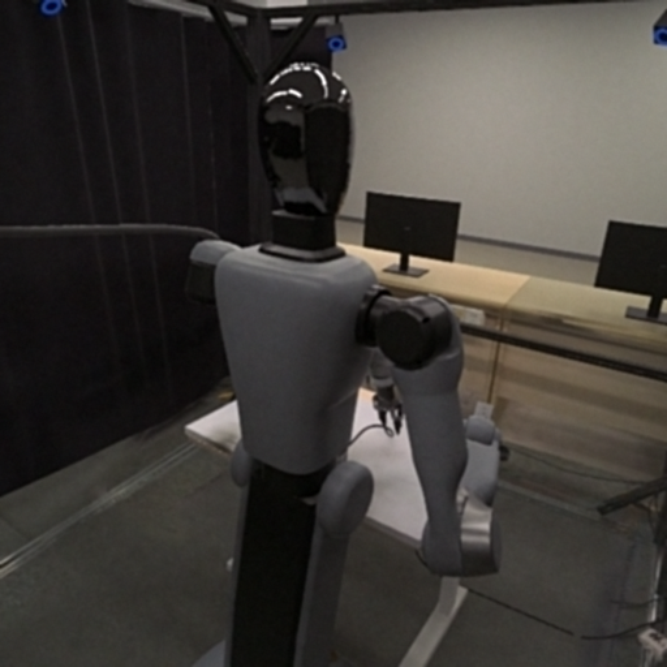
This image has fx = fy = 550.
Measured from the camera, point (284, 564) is 106 cm away.
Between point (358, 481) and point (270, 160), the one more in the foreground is point (270, 160).
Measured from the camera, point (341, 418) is 99 cm away.
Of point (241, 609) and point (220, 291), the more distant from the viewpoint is point (241, 609).
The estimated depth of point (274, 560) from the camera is 107 cm.
